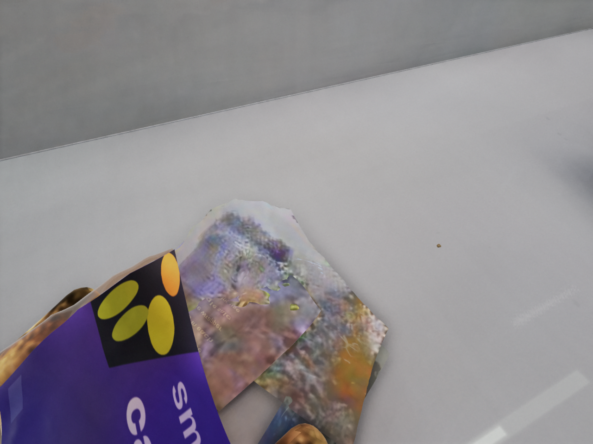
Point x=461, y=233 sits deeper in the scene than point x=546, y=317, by 3.0 centimeters.
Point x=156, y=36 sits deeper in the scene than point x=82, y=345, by 12.3 centimeters.
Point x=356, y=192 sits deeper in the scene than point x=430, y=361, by 6.2 centimeters.
